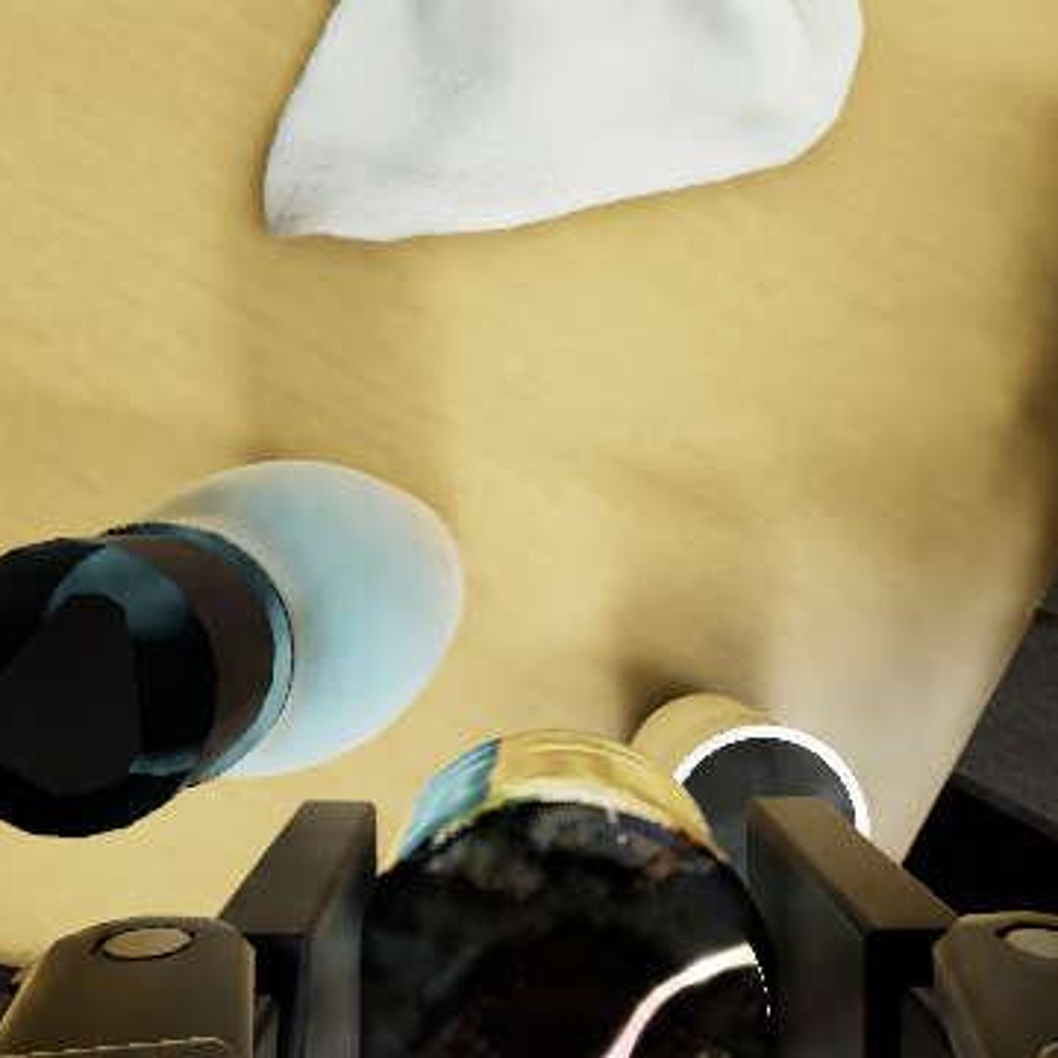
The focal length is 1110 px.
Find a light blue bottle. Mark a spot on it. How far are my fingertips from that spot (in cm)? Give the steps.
Where the fingertips would meet: at (557, 908), depth ≈ 10.7 cm
Light blue bottle: at (233, 595), depth ≈ 13.7 cm
Forward = object depth - fingertip depth = 13.7 - 10.7 = 3.0 cm
Right of the fingertips ≈ -3.8 cm
Down from the fingertips ≈ -2.8 cm
Straight-line distance = sqrt(forward^2 + right^2 + down^2) = sqrt(3.0^2 + (-3.8)^2 + (-2.8)^2) = 5.6 cm
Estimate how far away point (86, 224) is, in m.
0.38
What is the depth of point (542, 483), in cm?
38.5
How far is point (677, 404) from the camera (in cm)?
38.7
